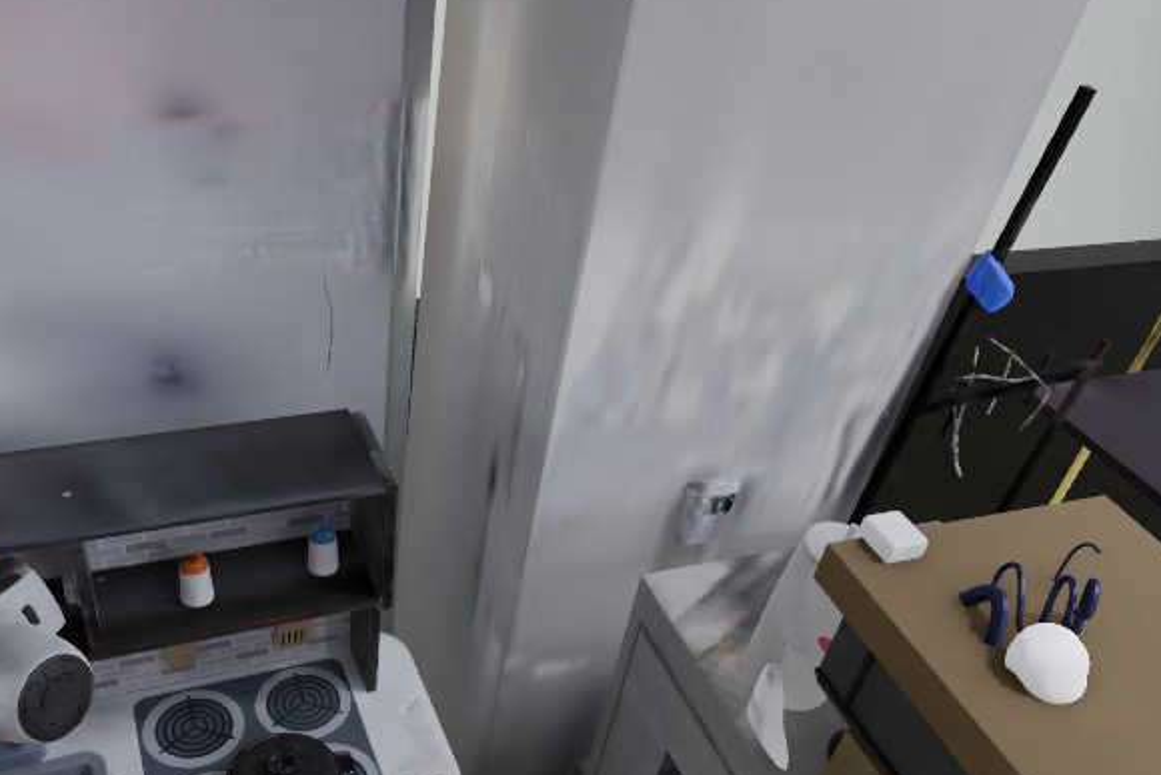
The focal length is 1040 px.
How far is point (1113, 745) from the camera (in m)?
0.766
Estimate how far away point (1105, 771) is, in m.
0.746
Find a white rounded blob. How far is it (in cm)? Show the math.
Location: (1037, 665)
Endpoints: (1021, 631), (1082, 692)
Apparent span = √((1082 - 1021)² + (692 - 631)²) = 86 px
Actual span ≈ 6.4 cm
Distance = focal length · actual span / apparent span = 1040 · 6.4 / 86 = 77.4 cm
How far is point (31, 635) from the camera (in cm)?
81.7
